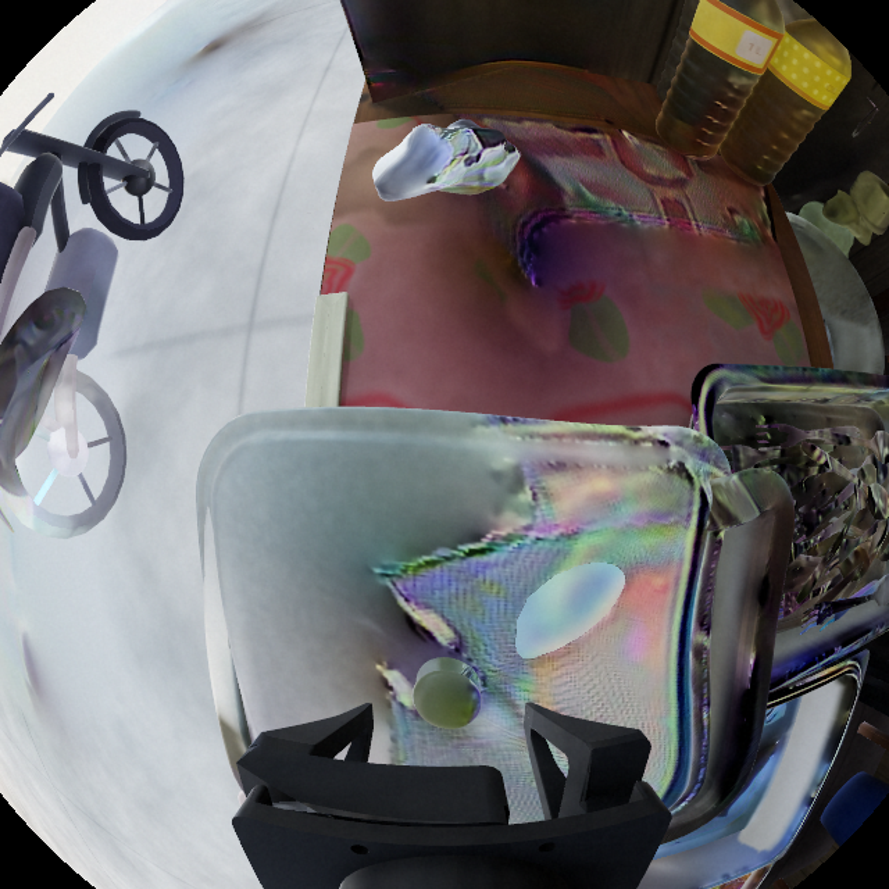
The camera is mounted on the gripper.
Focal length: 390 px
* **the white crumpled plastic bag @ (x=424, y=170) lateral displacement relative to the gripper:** 1.9cm to the left.
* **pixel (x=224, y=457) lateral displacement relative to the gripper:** 12.3cm to the left.
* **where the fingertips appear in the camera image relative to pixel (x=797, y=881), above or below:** Above.
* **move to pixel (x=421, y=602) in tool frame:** 1.3cm to the left, then 5.1cm up, then 2.6cm forward.
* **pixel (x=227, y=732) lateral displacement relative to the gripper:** 13.9cm to the left.
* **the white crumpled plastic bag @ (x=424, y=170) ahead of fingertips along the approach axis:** 8.6cm.
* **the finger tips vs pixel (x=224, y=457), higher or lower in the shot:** Lower.
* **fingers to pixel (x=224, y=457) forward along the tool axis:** 3.2cm.
